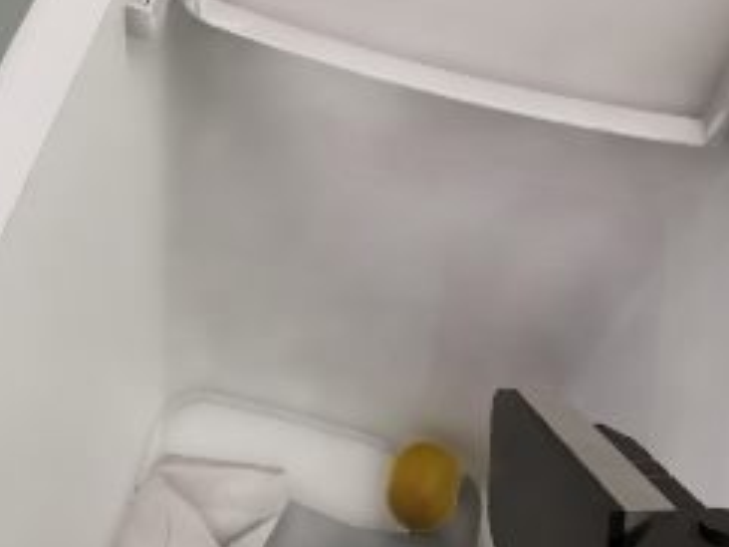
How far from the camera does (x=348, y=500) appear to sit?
55.4 centimetres

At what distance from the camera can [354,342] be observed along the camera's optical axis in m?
0.492

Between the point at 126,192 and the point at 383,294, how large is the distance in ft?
0.484

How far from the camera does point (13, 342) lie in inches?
9.94

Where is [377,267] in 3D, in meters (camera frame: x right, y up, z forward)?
(0.004, 0.002, 0.438)

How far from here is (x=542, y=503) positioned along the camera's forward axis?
0.135 metres

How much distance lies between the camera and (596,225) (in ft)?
1.255

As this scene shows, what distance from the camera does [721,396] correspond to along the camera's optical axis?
28.1 centimetres

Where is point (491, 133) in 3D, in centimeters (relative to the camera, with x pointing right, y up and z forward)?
(3.7, 4.3, 35.9)

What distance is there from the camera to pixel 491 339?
0.461 metres

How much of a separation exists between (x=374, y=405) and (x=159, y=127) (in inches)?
8.78

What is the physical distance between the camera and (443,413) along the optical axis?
0.527 m

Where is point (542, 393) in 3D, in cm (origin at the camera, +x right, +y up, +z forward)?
(2.1, -1.4, 14.7)

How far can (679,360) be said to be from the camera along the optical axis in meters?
0.319
